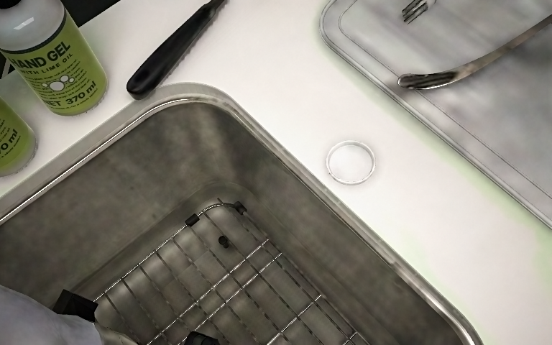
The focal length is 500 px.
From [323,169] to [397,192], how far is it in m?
0.068

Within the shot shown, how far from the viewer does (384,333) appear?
580 mm

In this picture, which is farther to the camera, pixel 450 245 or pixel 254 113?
pixel 254 113

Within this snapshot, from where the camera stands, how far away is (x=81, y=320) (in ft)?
1.059

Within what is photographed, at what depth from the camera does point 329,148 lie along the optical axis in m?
0.461

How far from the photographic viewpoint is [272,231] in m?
0.673

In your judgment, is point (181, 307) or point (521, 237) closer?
point (521, 237)

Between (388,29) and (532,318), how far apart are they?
0.985 ft

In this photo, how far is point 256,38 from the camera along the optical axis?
0.531m

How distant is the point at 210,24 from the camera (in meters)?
0.547

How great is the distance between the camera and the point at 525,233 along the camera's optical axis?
0.406 metres

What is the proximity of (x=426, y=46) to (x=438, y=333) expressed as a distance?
10.70 inches

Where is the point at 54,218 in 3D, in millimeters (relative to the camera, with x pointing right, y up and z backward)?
(-235, -49, -534)

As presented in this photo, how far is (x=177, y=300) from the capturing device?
661 mm

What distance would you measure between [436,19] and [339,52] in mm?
107

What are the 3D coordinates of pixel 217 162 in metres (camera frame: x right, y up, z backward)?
(-0.074, 0.013, -0.638)

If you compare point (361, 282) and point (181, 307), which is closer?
point (361, 282)
